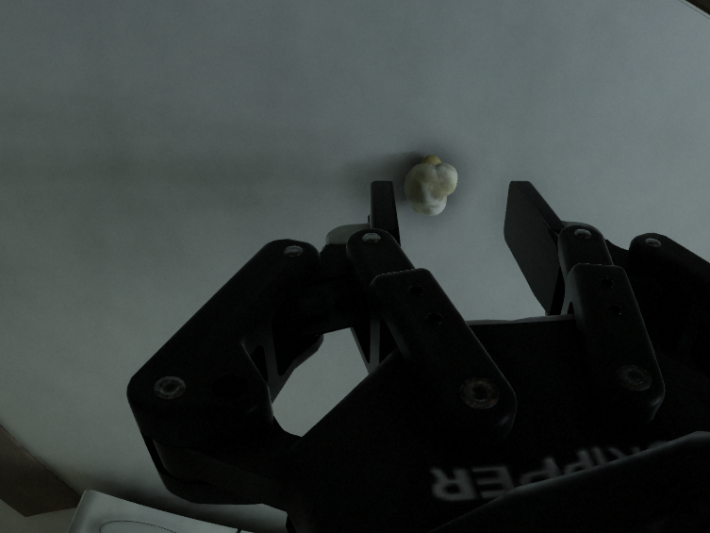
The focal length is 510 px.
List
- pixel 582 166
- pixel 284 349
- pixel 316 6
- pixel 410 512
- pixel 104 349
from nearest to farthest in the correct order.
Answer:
pixel 410 512
pixel 284 349
pixel 316 6
pixel 582 166
pixel 104 349

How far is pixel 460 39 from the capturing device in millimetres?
168

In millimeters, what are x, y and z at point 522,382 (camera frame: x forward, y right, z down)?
(82, 28, 20)

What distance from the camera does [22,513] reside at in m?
0.354

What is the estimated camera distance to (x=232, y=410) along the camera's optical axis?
0.247 ft

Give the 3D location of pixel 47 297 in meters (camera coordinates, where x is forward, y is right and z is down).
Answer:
(0.230, -0.157, 0.021)

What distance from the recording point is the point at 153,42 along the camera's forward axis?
0.551 feet

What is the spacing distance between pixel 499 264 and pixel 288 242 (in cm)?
12.5

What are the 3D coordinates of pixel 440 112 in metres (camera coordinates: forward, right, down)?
(0.182, 0.032, -0.057)

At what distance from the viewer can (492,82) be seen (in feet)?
0.577

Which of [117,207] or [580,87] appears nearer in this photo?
[580,87]

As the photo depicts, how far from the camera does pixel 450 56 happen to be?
0.171 m

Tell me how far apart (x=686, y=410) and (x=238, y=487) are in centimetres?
7.6

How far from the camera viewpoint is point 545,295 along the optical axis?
132 mm

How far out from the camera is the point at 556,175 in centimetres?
19.5

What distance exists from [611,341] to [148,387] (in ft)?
0.254

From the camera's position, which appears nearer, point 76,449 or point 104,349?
point 104,349

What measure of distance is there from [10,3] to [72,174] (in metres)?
0.079

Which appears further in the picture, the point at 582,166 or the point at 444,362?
the point at 582,166

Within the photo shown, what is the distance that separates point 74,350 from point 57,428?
8.2 centimetres

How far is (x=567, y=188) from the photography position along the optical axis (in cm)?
19.8

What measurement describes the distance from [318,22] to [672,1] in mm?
142

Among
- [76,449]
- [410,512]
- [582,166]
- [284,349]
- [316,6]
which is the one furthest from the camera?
[76,449]
